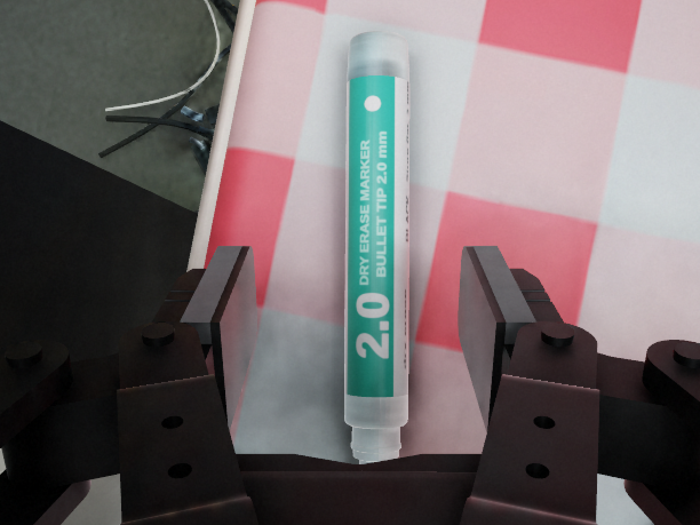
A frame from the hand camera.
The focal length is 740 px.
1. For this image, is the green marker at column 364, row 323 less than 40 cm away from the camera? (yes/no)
yes
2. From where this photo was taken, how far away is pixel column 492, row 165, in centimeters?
About 19.8 cm.
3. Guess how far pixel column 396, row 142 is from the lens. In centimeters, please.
18.5 cm or so.
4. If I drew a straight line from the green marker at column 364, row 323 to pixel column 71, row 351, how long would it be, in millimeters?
Estimated: 385 mm.
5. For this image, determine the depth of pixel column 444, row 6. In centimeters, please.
Maybe 20.0 cm.
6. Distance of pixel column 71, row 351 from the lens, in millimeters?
It's roughly 512 mm from the lens.
